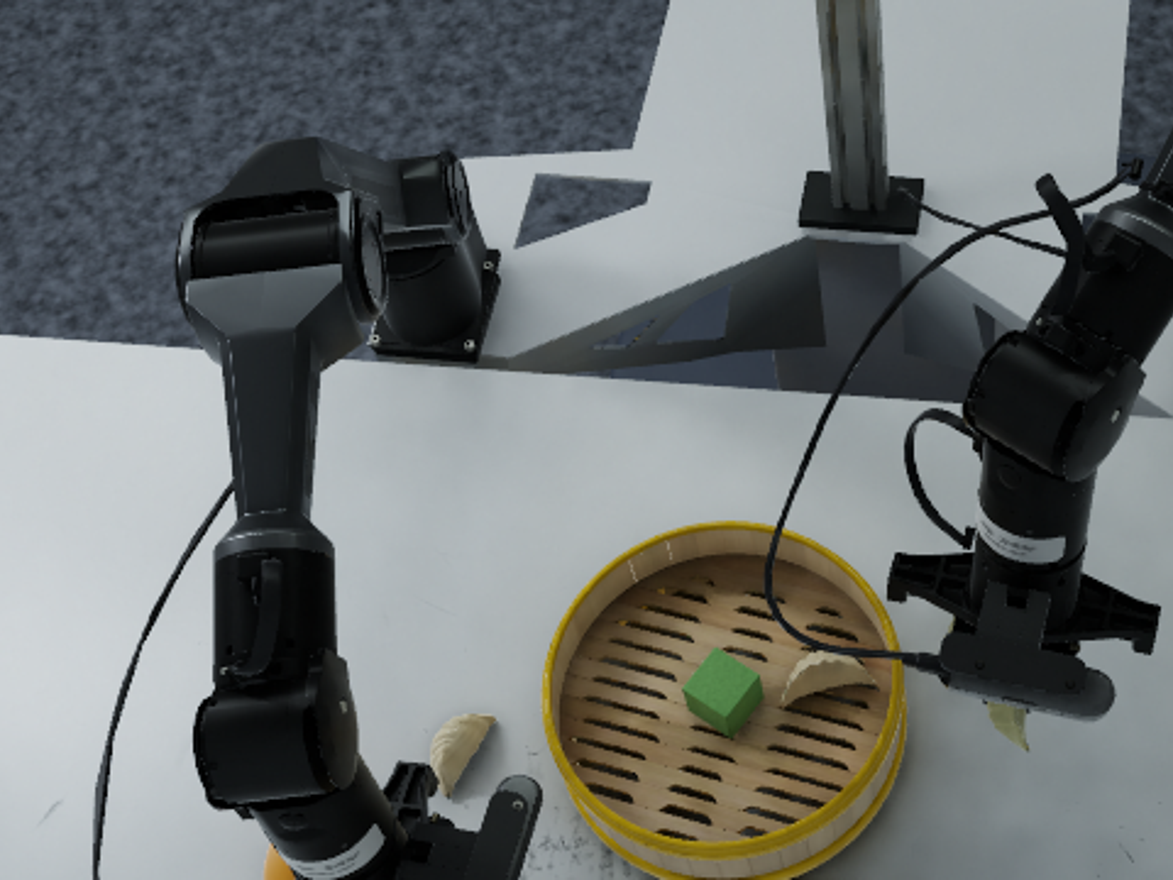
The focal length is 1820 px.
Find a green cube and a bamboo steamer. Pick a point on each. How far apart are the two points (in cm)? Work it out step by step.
Green cube: at (736, 685), depth ~ 109.0 cm
Bamboo steamer: at (744, 859), depth ~ 104.7 cm
Offset in the image plane ~ 9.4 cm
Depth offset = 109.0 - 104.7 = 4.3 cm
Total distance = sqrt(offset in the image plane**2 + depth offset**2) = sqrt(9.4**2 + 4.3**2) = 10.3 cm
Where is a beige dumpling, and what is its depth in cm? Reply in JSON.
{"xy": [460, 749], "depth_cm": 112.4}
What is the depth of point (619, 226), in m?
1.377
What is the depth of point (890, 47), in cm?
145.0
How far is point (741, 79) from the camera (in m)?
1.446
